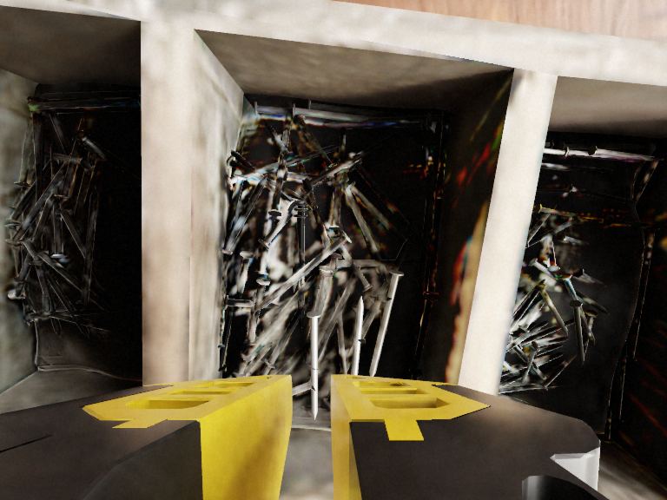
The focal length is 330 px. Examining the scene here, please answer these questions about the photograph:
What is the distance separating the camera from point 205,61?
3.48 inches

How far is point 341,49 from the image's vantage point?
0.271 feet

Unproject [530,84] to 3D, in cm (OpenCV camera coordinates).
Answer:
(5.1, -4.3, 8.4)

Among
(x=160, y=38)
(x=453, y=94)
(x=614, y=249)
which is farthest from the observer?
(x=614, y=249)

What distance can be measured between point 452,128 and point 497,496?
0.12 metres

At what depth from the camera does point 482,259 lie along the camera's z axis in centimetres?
9.1

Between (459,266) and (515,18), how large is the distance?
14.8cm

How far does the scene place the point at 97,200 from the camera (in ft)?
0.42

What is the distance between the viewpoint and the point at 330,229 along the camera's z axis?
115 millimetres

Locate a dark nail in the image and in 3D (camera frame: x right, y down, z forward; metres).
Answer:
[85, 286], at (-0.100, 0.015, 0.132)

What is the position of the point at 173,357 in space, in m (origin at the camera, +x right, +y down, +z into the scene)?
(-0.046, 0.031, 0.093)

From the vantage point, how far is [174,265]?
89 mm

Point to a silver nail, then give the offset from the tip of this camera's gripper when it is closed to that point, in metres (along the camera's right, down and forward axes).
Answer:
(376, 354), offset (0.022, -0.005, 0.023)

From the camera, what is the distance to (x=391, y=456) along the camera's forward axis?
30mm

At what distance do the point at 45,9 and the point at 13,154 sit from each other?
3.42 inches

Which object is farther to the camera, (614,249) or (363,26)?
(614,249)

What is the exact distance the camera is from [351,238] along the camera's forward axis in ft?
0.39

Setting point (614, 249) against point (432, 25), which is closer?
point (432, 25)

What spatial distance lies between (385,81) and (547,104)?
0.149 feet
